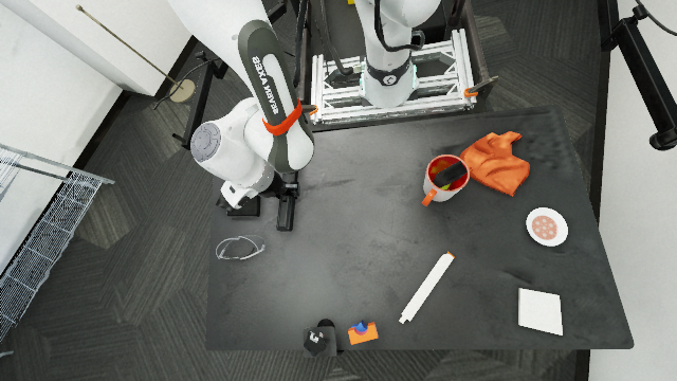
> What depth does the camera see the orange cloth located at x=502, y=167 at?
The orange cloth located at x=502, y=167 sits about 64 centimetres away.
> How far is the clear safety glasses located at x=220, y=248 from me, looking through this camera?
Depth: 73 centimetres.
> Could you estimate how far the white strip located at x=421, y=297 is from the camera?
It's 60 centimetres away.
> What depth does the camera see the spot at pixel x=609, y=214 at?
Roughly 120 centimetres from the viewpoint.
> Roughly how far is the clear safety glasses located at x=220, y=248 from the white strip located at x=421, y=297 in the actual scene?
58 centimetres
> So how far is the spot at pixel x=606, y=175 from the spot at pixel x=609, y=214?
Approximately 23 centimetres.
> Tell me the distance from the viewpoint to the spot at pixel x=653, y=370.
The spot at pixel x=653, y=370 sits about 85 centimetres away.
